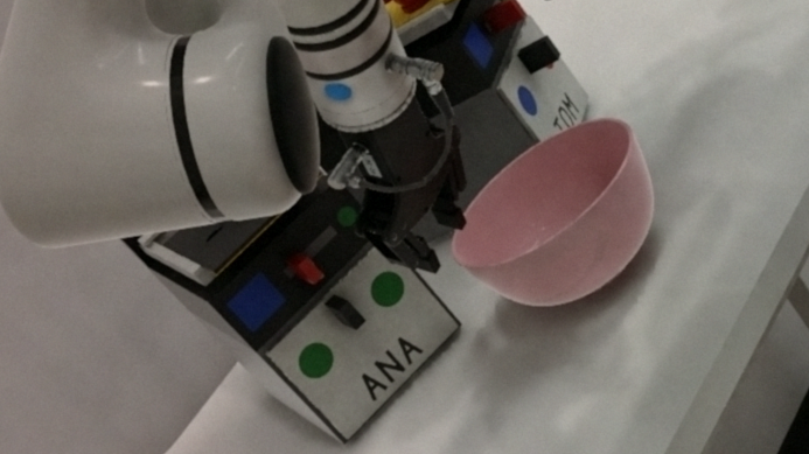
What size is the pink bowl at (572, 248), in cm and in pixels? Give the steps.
Physical size ≈ 13.5 cm
Edges: (484, 283), (643, 156)
Size in pixels = √((643 - 484)² + (283 - 156)²) = 203 px
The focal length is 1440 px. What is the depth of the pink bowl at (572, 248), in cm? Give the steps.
Depth = focal length · physical size / size in pixels = 1440 · 13.5 / 203 = 95.8 cm
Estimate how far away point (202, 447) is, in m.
1.192
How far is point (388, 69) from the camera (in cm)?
76.8
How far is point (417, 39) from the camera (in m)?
1.128
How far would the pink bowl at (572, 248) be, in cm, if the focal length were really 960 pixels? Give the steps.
Depth = focal length · physical size / size in pixels = 960 · 13.5 / 203 = 63.8 cm
